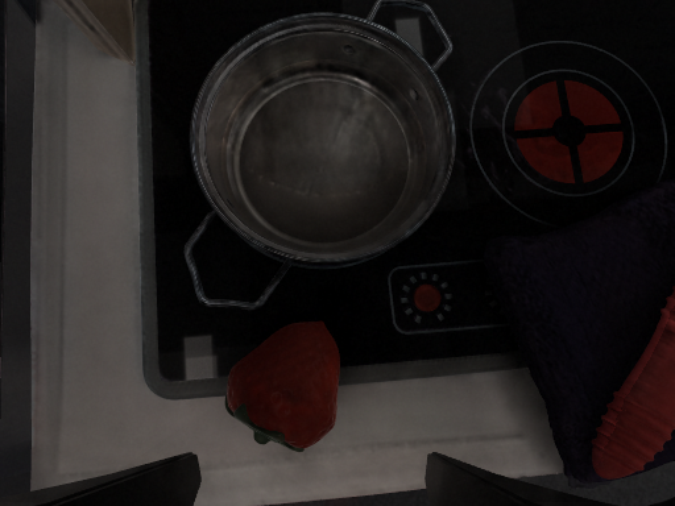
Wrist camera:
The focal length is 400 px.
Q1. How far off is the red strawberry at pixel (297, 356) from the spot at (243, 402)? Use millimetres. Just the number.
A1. 23

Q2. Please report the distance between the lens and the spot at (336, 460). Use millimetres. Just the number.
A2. 167

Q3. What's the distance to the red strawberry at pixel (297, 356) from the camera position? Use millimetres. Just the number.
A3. 138

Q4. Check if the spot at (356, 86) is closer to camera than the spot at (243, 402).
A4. No.

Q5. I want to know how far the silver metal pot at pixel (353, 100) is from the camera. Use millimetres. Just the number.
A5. 183

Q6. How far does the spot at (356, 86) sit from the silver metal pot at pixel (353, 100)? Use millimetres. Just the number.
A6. 7

